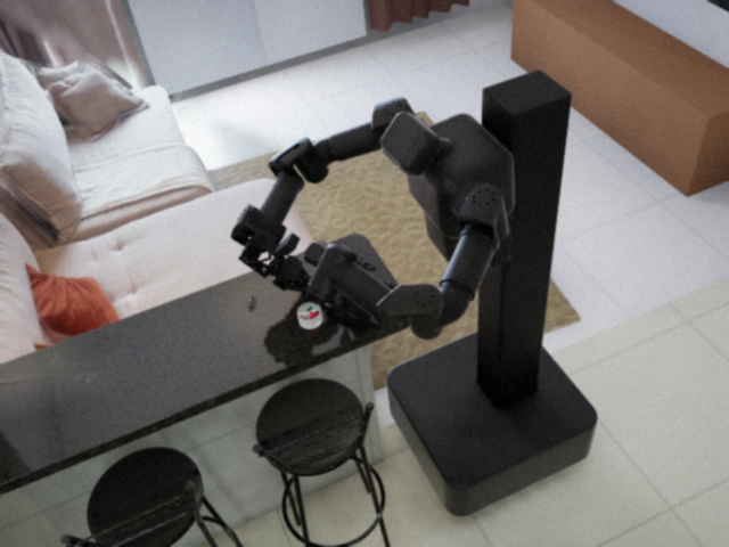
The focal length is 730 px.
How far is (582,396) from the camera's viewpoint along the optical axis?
104.43 inches

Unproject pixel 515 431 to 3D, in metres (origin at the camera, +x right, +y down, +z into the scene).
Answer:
(0.535, 0.560, 2.575)

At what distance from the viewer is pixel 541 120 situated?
1811mm

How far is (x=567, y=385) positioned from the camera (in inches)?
105.84

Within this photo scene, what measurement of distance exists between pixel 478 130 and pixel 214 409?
1.18m

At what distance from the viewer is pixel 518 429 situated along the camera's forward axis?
2.58 meters

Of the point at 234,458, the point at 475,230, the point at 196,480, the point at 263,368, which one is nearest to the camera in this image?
the point at 475,230

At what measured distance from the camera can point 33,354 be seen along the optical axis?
6.770 feet

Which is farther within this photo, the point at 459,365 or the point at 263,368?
the point at 459,365

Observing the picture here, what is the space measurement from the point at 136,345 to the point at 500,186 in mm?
1098

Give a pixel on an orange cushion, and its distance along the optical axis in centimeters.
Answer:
(54,295), 296.4 centimeters

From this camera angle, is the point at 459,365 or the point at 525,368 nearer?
the point at 525,368

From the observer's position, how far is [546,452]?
8.330 ft

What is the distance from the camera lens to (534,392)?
268.1 cm

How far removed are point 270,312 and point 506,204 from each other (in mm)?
734

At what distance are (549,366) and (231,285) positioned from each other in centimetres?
128.2

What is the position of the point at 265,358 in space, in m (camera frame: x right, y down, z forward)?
(-0.268, 0.231, 1.975)

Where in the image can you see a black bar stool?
[137,504]

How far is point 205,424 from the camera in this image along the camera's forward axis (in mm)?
2305
